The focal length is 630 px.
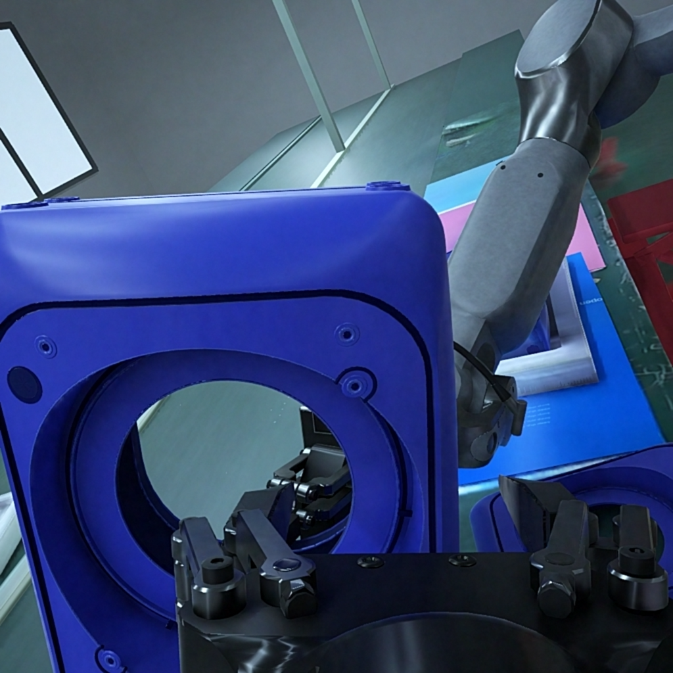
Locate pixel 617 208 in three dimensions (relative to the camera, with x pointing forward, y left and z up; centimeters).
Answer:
(182.0, -81.6, 37.1)

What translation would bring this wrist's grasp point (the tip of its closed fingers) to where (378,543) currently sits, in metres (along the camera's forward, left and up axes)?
(0.023, 0.005, -0.030)

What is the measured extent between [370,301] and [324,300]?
15 mm

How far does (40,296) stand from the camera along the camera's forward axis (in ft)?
0.63

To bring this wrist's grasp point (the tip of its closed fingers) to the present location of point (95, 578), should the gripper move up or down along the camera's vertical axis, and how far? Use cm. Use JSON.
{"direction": "down", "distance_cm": 4.5}

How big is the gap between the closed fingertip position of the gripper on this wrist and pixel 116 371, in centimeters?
11.3

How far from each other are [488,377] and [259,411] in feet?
2.24

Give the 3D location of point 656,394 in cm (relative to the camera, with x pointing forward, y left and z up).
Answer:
(69.6, -35.6, -6.4)

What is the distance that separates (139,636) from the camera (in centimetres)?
25.5

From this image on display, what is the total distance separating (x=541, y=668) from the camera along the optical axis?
0.08 meters

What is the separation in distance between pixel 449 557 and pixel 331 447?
0.23 m

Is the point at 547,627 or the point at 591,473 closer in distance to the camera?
the point at 547,627

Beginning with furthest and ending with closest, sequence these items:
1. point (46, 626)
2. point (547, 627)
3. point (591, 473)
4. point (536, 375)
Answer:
point (536, 375), point (591, 473), point (46, 626), point (547, 627)

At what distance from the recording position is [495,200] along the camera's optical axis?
534 millimetres

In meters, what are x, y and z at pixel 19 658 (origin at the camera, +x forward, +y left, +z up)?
(0.793, 0.402, -0.408)

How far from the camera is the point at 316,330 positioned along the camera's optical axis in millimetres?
195

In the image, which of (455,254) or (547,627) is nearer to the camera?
(547,627)

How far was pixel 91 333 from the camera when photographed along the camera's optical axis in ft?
0.64

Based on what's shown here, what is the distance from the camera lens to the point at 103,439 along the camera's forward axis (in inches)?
9.58

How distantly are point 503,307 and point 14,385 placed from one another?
37.9cm

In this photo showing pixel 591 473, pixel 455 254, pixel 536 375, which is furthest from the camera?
pixel 536 375

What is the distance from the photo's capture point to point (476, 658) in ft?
0.26

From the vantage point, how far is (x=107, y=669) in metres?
0.24

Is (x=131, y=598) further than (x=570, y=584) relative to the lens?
Yes

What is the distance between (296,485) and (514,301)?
264 millimetres

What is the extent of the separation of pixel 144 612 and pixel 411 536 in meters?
0.12

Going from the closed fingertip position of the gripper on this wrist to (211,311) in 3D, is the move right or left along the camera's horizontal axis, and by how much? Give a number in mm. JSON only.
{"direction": "left", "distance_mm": 59}
